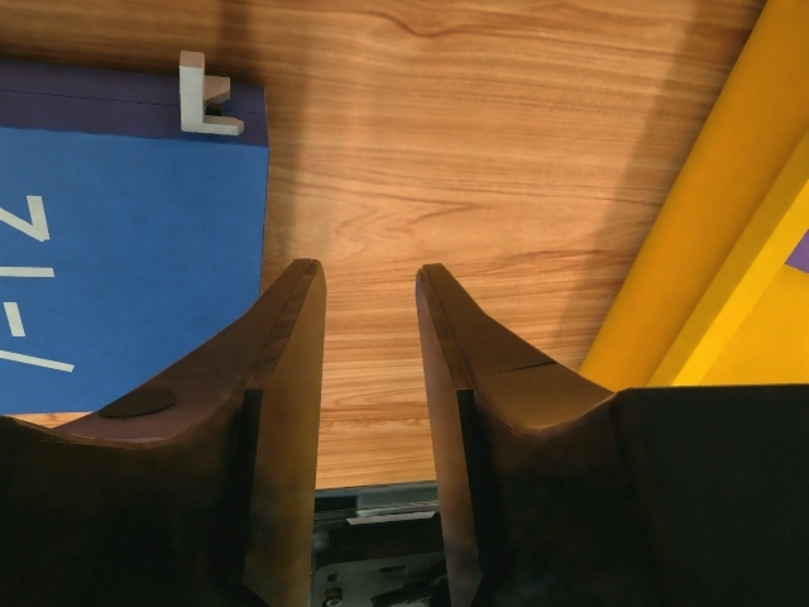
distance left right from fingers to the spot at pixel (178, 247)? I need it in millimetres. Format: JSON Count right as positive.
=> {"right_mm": -54}
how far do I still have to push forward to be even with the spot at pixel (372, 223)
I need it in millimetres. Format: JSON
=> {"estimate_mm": 68}
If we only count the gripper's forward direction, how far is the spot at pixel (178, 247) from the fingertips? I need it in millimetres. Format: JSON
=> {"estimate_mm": 32}
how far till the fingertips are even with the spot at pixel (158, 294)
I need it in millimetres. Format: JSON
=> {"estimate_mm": 26}
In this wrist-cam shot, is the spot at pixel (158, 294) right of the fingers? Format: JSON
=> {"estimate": false}
